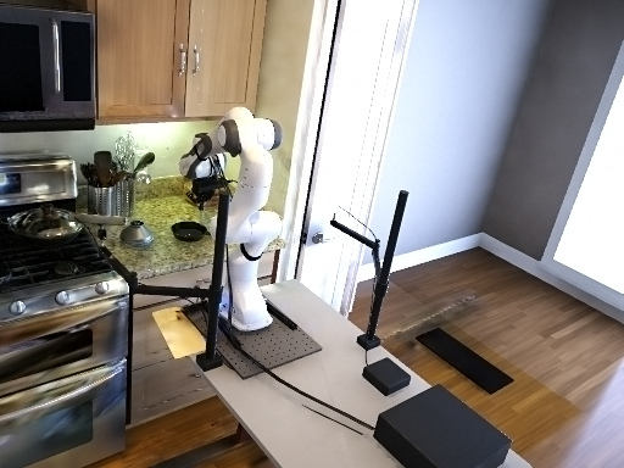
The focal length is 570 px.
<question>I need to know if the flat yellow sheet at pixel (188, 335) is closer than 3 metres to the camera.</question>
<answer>yes</answer>
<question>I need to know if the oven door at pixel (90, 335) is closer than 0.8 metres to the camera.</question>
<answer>no</answer>
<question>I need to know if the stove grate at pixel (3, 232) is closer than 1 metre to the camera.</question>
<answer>no</answer>
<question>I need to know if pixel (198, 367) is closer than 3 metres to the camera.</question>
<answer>yes</answer>
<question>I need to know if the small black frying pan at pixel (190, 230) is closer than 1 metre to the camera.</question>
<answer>no</answer>
